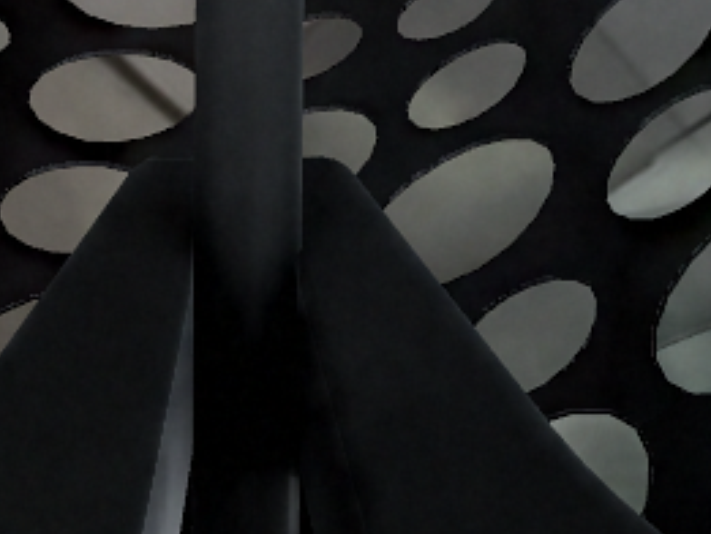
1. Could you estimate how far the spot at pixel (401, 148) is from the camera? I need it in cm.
39.4 cm.
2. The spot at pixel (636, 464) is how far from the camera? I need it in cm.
86.3 cm.
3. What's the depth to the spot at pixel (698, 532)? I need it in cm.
29.6 cm.
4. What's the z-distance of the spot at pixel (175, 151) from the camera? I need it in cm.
38.9 cm.
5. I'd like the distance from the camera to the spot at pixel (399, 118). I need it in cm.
40.2 cm.
